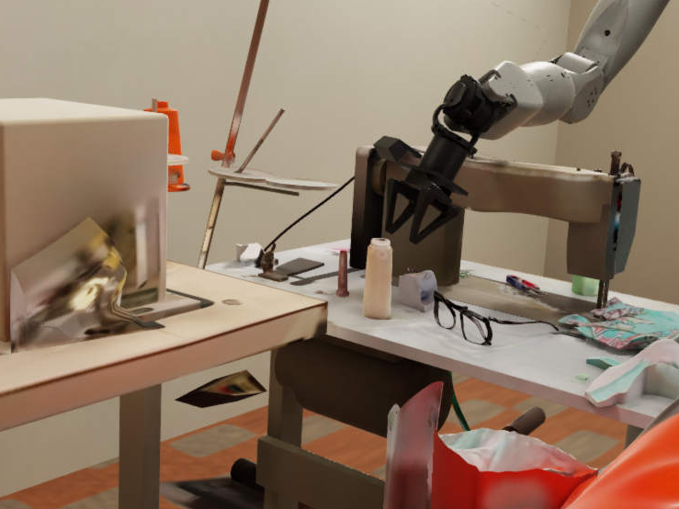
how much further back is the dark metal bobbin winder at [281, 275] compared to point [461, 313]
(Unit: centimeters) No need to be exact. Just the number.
30

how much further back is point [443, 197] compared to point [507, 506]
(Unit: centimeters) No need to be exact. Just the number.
34

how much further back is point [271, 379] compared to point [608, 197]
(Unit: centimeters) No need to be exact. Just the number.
38

